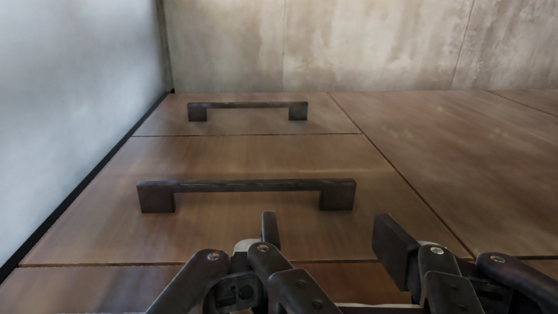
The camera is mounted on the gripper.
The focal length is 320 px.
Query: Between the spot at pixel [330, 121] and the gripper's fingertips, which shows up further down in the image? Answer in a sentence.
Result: The gripper's fingertips are further down in the image.
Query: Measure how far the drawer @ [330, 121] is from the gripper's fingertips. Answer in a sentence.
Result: The separation between the fingertips and the drawer @ [330, 121] measures 43.6 centimetres.
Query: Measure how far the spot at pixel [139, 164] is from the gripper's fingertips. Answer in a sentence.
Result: The separation between the fingertips and the spot at pixel [139, 164] measures 32.4 centimetres.
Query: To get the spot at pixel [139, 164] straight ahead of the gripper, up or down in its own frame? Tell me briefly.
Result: Shift down.
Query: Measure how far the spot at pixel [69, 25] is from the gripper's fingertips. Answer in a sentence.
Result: The separation between the fingertips and the spot at pixel [69, 25] measures 38.0 centimetres.
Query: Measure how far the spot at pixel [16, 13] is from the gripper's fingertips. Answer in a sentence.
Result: The separation between the fingertips and the spot at pixel [16, 13] measures 32.6 centimetres.
